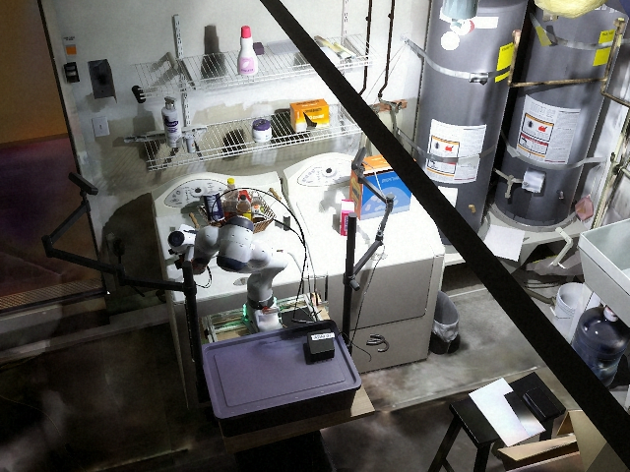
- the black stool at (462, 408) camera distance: 3.0 m
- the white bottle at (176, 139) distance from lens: 3.5 m
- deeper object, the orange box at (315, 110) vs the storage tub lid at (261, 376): the orange box
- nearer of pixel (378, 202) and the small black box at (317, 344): the small black box at (317, 344)
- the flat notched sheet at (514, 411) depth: 3.0 m
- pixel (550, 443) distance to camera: 2.7 m
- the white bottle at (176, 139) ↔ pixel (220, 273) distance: 0.7 m
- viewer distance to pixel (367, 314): 3.7 m
